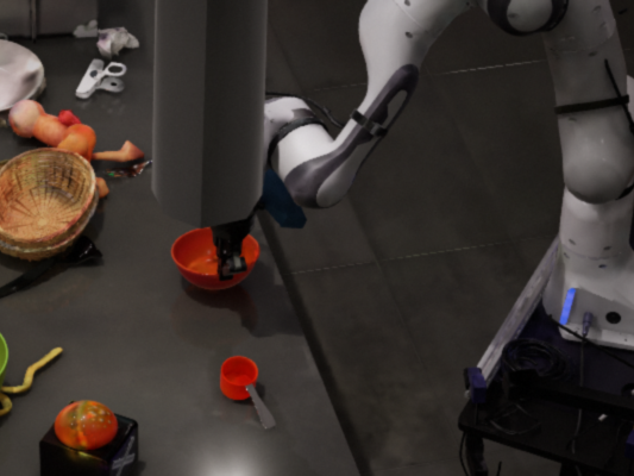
Q1. What's the depth of the orange plush toy at (31,117) in this frame? Roughly is fine.
A1. ~4.7 m

Q2. What's the depth of the white crumpled paper at (121,36) in this frame? Roughly is fine.
A2. ~4.9 m

Q3. What's the depth of the spot at pixel (578,71) in this frame? Roughly is fine.
A3. ~4.2 m

Q4. What's the depth of the wicker basket at (14,220) in this frame? Roughly is fine.
A4. ~4.6 m

Q5. What's the depth of the spot at pixel (381,434) in this frame? Roughly is fine.
A5. ~5.6 m

Q6. What's the depth of the spot at pixel (355,208) in this frame? Roughly is fine.
A6. ~6.1 m

Q7. What's the depth to the spot at pixel (129,461)? Roughly is fine.
A7. ~4.1 m

Q8. the spot at pixel (100,41) or the spot at pixel (296,155) nearer to camera
A8. the spot at pixel (296,155)

